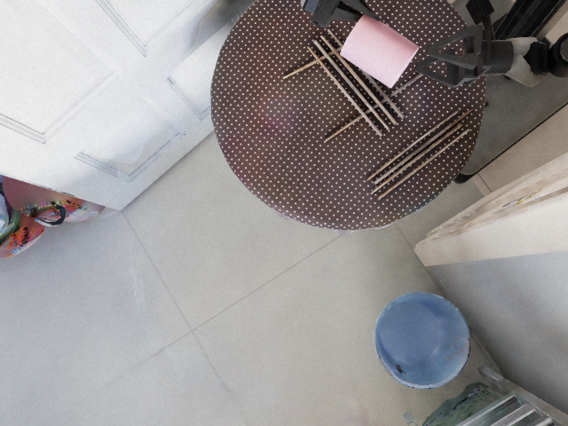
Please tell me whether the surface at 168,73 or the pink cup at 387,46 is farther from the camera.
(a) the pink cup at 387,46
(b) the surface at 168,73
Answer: b
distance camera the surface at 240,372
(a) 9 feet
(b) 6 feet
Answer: b
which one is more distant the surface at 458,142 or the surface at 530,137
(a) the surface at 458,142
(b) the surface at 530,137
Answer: b
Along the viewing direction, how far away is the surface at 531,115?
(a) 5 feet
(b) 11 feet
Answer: a
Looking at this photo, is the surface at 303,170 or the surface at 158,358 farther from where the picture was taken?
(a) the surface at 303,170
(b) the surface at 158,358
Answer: b
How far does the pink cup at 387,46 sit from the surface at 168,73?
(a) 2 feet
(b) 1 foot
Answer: a
